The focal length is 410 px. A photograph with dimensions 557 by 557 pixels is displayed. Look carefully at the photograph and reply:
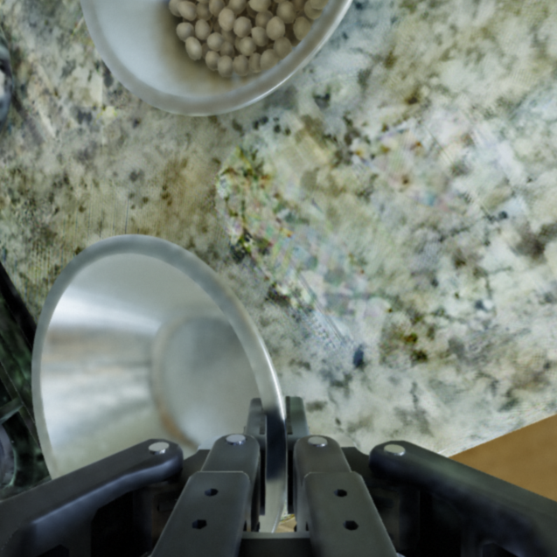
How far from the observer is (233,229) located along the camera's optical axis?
0.757 ft

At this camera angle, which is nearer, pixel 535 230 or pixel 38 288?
pixel 535 230

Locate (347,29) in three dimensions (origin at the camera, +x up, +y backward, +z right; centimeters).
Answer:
(11.8, -19.3, 3.3)

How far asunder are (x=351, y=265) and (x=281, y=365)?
71 mm

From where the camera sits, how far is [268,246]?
8.80 inches

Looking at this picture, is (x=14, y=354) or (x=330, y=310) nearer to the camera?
(x=330, y=310)

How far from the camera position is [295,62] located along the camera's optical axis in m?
0.155

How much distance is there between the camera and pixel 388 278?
20.1 cm

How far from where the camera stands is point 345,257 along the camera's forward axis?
0.208 meters

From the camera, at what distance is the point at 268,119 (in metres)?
0.214

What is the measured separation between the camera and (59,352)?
19.4 cm

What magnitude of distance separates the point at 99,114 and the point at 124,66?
0.082m

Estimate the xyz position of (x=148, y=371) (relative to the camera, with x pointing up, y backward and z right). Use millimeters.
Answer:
(-50, -218, -70)

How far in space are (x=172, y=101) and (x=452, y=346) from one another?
171 millimetres

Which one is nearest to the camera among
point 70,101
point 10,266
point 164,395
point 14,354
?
point 164,395

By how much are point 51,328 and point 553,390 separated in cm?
22.9

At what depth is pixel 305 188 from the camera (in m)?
0.211

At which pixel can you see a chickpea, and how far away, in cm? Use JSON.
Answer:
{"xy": [204, 45], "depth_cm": 20.9}
